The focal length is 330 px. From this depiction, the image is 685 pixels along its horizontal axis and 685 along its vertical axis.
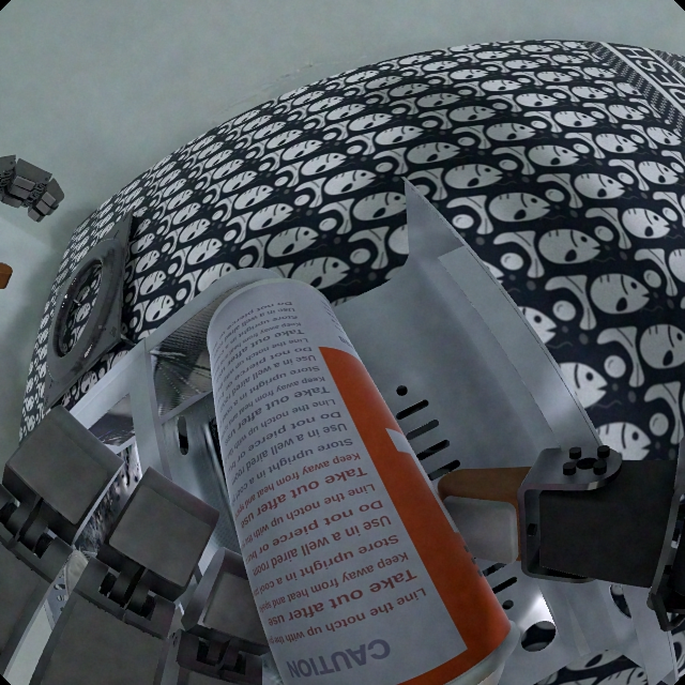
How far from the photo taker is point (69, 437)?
7.1 centimetres

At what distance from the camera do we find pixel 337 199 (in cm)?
23.8

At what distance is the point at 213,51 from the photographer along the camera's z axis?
1.027 ft

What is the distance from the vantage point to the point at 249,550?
0.072 m

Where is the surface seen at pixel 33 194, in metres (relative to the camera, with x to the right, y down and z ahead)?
(-0.467, -0.224, 0.302)

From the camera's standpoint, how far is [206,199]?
0.312 m

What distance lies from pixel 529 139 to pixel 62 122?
2.234ft

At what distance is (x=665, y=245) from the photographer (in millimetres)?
134

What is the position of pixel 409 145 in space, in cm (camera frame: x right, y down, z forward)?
(5.5, -16.2, 23.3)

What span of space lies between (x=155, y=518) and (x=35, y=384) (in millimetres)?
548

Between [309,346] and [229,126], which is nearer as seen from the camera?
[309,346]

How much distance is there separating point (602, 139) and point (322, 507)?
31.3 centimetres

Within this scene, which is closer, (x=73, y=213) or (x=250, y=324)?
(x=250, y=324)

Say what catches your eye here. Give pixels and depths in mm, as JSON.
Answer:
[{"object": "gas canister", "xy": [365, 608], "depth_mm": 51}, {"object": "black pan support tray", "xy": [86, 355], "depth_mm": 268}]

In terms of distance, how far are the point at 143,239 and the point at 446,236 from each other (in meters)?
0.371

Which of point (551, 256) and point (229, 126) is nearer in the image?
point (551, 256)

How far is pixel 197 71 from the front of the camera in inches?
13.24

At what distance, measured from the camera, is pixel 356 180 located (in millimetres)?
238
